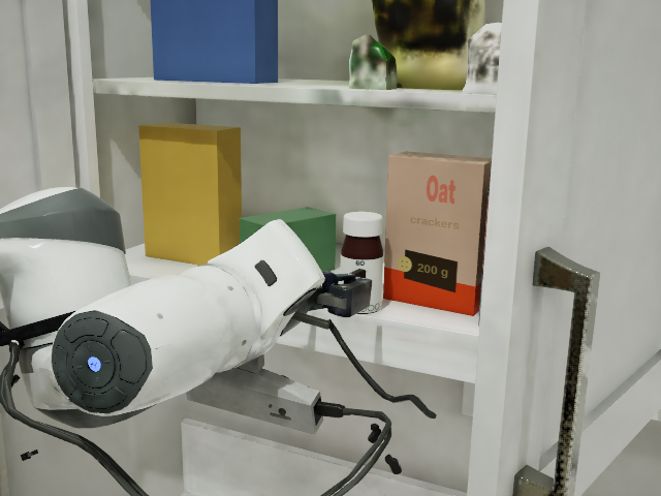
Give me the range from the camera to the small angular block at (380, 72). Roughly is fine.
81 cm
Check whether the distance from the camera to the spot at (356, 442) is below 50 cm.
No
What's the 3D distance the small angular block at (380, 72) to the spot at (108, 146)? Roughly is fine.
44 cm
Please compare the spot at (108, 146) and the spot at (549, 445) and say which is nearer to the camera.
The spot at (549, 445)
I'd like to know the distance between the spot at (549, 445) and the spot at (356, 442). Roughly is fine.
80 cm
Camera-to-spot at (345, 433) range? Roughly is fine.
124 cm
